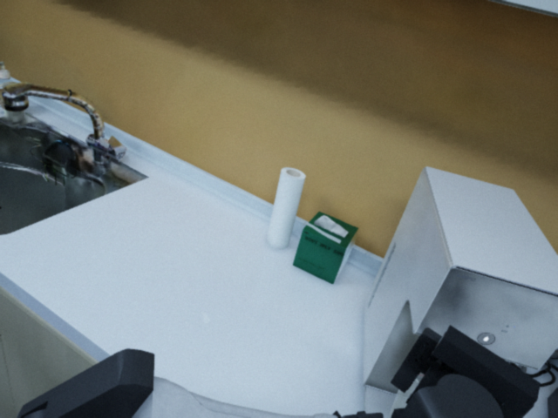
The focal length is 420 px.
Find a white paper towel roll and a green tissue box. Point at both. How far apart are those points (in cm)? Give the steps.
White paper towel roll: at (275, 240), depth ~ 111.1 cm
Green tissue box: at (316, 245), depth ~ 102.3 cm
Gap across the image ~ 10.1 cm
Depth gap = 111.1 - 102.3 = 8.8 cm
Distance = sqrt(gap across the image**2 + depth gap**2) = sqrt(10.1**2 + 8.8**2) = 13.4 cm
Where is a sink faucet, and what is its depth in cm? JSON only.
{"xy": [16, 94], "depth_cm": 106.1}
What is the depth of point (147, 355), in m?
0.300
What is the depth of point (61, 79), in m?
1.505
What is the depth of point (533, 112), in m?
0.829
